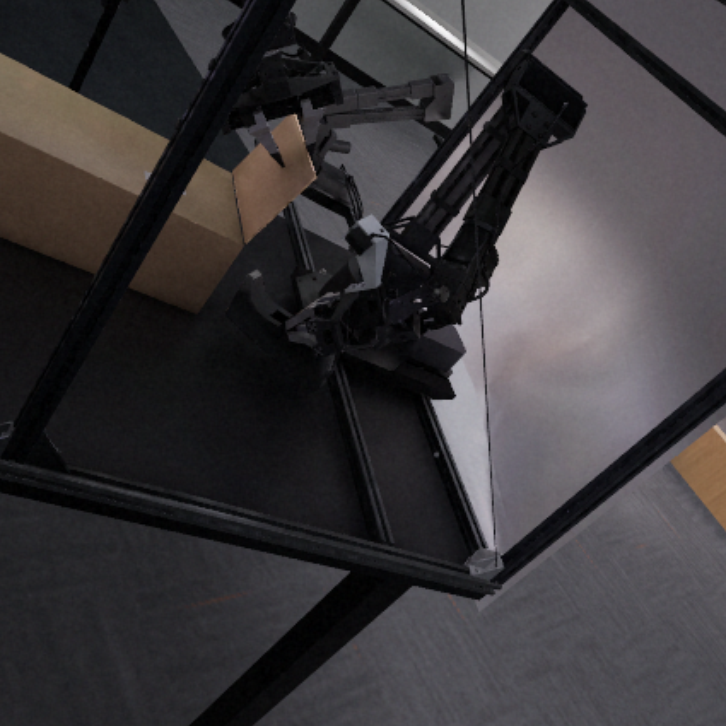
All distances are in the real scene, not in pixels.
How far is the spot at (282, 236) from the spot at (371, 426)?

43.4cm.

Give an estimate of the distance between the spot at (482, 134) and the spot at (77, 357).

66.2cm.

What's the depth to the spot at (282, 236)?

133.9cm.

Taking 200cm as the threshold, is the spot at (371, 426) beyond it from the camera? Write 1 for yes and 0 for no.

0

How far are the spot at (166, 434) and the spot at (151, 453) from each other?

3.8cm.

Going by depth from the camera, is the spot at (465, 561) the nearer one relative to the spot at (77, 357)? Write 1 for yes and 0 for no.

0

